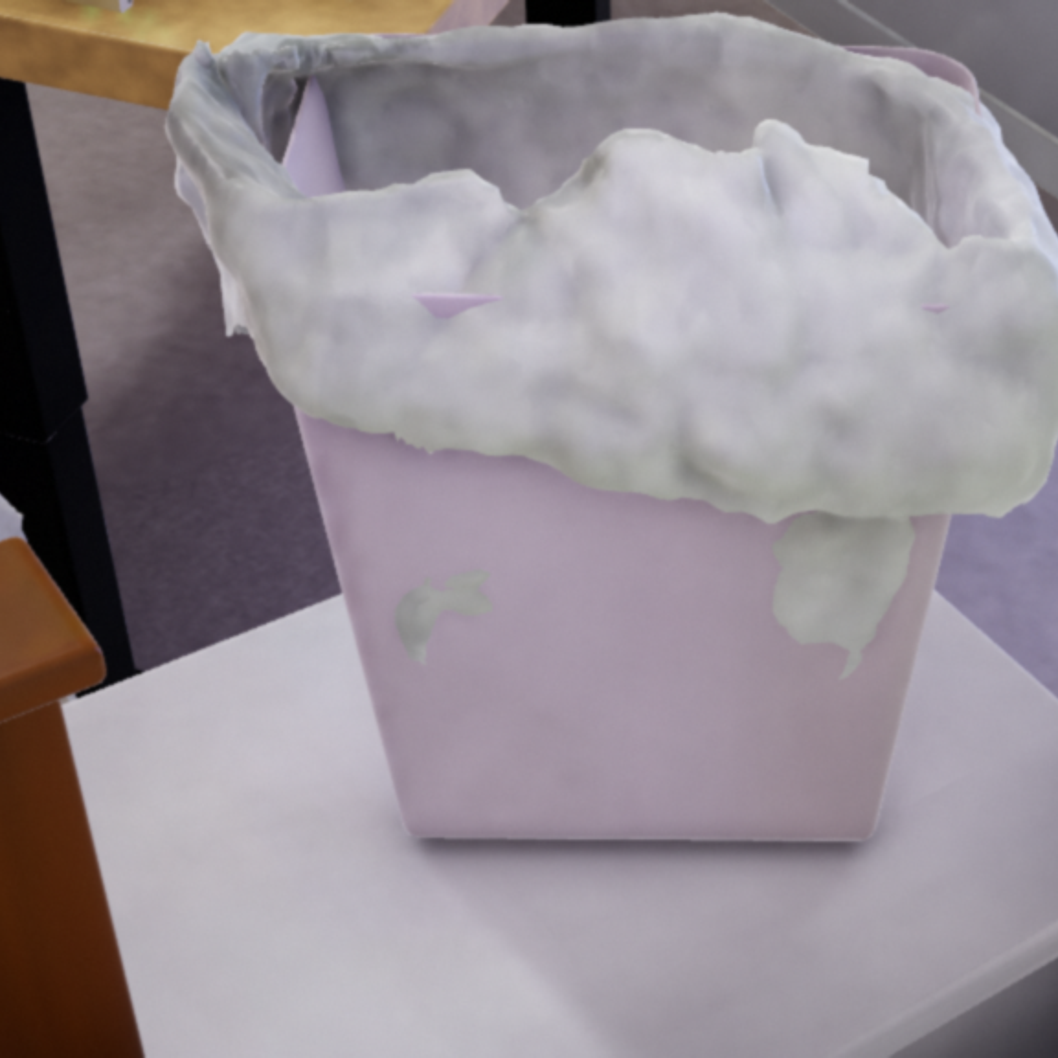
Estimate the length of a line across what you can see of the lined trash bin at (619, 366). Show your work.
True size ≈ 30.3 cm
Edge pixels: (613, 20), (649, 839)
Size in the image = √((649 - 613)² + (839 - 20)²) = 820 px
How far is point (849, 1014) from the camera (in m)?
0.79
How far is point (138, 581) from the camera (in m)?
1.99
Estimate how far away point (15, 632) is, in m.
0.62
